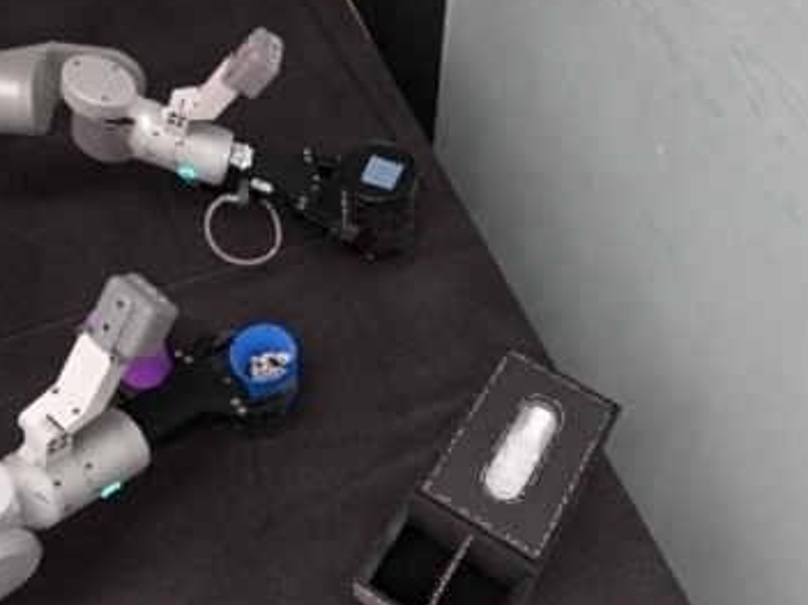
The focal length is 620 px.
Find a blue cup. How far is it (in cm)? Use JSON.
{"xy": [252, 341], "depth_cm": 60.9}
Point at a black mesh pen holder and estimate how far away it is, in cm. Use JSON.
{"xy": [362, 164], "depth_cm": 66.9}
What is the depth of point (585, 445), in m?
0.558
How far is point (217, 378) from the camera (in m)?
0.548
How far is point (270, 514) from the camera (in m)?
0.600
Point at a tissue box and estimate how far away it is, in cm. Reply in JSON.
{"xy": [502, 410], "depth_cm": 56.6}
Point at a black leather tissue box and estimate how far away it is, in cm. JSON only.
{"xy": [454, 564], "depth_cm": 50.2}
